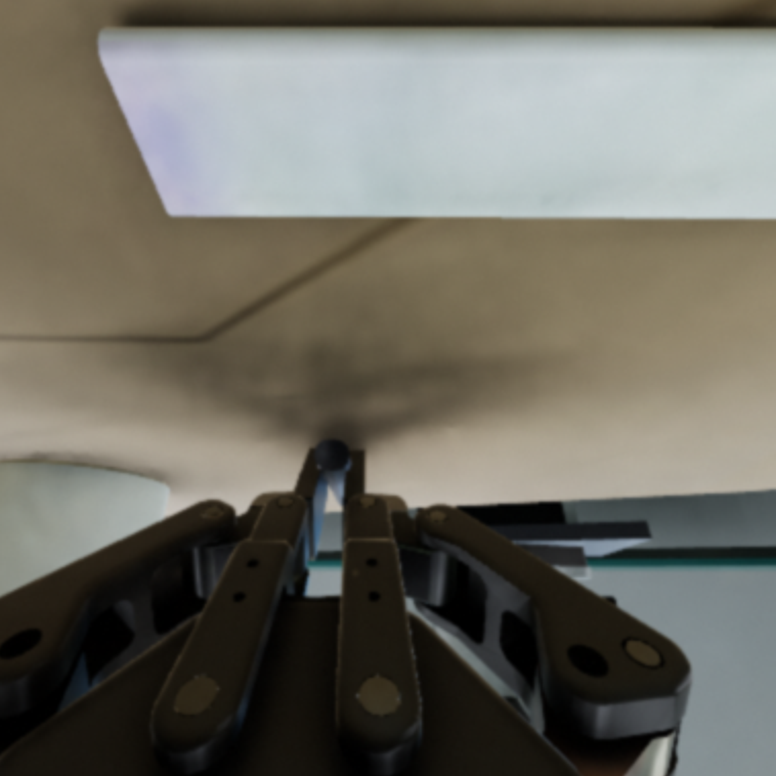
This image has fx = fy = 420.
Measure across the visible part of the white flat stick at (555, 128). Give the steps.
Real span ~ 2.0 cm
Edge pixels: (555, 29), (555, 217)
Apparent span = 217 - 29 = 188 px
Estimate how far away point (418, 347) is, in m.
0.091
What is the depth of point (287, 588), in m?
0.091
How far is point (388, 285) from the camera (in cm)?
7.2
